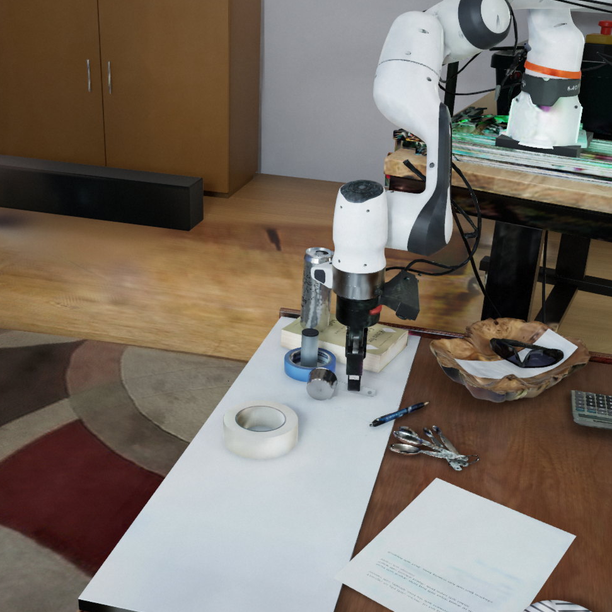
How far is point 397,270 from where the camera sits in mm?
3217

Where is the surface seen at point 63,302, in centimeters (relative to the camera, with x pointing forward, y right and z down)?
(282.3, -79.3, -1.1)

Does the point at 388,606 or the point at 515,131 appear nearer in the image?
the point at 388,606

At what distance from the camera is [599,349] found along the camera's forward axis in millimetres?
2661

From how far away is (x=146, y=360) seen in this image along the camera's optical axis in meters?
2.437

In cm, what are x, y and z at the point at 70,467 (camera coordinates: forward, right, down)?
(195.1, -53.3, 36.5)

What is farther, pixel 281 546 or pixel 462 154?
pixel 462 154

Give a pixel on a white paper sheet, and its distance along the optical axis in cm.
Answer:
(476,554), 112.3 cm

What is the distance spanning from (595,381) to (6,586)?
115.6cm

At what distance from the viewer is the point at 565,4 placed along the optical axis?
1.625 metres

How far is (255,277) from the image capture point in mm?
3094

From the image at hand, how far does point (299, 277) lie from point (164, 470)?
50.89 inches

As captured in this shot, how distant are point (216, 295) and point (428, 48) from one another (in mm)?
1630

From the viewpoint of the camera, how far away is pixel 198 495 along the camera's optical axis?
1.211 m

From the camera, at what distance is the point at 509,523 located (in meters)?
1.184

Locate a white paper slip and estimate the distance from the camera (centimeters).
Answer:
[489, 369], 155.5 centimeters

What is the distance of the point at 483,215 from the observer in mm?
1784

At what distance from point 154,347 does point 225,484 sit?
1320mm

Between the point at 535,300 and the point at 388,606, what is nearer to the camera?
the point at 388,606
